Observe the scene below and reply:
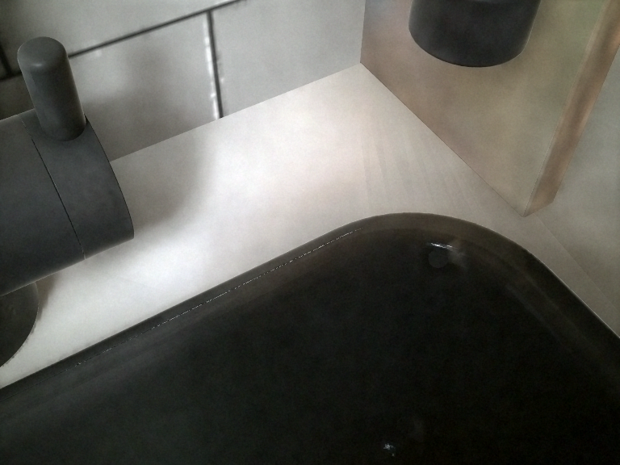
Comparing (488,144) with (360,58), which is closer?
(488,144)

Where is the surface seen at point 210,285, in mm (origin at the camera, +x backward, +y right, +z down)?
(-160, -23, 12)

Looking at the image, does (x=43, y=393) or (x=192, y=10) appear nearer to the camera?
(x=43, y=393)

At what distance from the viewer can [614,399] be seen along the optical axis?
139 millimetres

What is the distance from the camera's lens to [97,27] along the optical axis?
15.5 cm

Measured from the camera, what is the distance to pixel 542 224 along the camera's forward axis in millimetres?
171

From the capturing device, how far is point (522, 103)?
0.509ft

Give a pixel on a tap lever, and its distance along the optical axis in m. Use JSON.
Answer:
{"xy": [73, 159], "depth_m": 0.130}

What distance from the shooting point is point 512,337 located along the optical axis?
0.157 meters

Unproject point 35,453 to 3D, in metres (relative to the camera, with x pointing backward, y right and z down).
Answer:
(-0.141, -0.056, 0.045)

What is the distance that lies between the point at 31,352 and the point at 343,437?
8.8 centimetres

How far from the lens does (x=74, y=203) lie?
130mm

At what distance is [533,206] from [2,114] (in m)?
0.127

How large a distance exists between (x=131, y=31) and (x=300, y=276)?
0.226ft

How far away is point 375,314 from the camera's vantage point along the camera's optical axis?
17.3 cm

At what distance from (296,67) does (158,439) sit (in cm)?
10.6

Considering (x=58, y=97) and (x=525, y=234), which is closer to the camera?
(x=58, y=97)

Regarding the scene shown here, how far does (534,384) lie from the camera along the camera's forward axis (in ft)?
0.510
